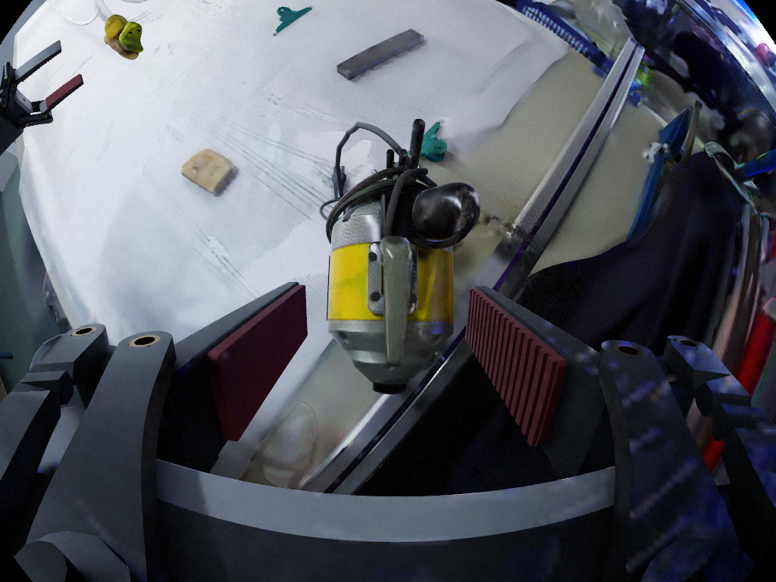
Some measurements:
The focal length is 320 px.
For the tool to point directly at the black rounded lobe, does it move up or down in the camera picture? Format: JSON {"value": "up"}
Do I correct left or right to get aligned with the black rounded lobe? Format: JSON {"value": "right"}
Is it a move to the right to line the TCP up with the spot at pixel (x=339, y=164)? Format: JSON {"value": false}
